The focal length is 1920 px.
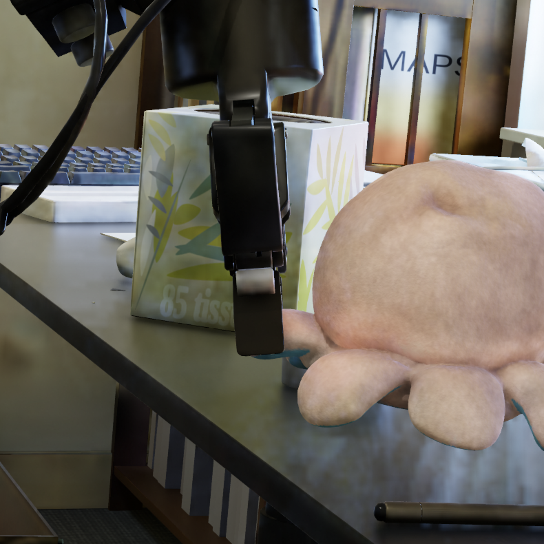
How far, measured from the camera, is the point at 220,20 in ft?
2.839

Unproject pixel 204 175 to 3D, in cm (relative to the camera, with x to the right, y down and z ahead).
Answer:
(-4.1, -5.9, 117.4)

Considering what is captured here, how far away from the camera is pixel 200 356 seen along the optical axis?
1.104 metres

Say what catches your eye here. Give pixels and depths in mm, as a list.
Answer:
- dark grey pen (482, 510): 798 mm

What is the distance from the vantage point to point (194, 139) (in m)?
1.174

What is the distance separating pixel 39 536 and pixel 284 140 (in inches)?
51.03

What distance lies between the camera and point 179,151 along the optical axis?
1.178 metres

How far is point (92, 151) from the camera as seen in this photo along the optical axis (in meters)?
1.880

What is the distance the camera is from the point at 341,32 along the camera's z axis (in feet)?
8.385

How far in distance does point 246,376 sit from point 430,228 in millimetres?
252

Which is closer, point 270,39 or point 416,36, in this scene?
point 270,39

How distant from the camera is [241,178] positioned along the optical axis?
0.834 m

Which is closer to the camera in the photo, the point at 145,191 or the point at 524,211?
the point at 524,211

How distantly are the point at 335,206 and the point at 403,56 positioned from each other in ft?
4.781

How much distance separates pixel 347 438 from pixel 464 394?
0.130m

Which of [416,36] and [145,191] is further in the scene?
[416,36]

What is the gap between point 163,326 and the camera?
46.71 inches

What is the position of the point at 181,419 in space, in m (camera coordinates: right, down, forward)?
(-0.046, 0.076, 0.987)
